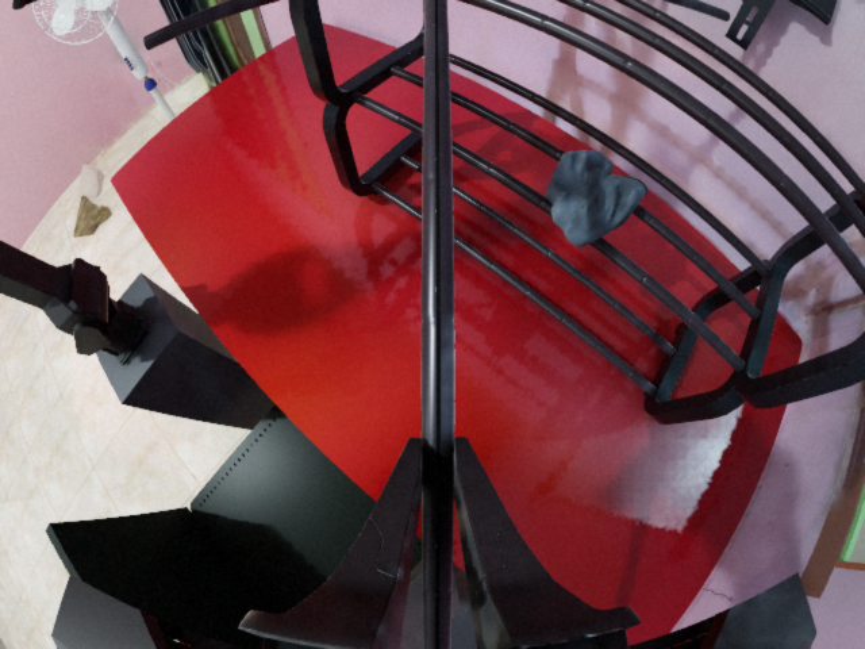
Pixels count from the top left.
**Question:** From the fingertips, how far forward (along the gripper axis) is the black metal rack at (829, 227)?
**Answer:** 4.8 centimetres.

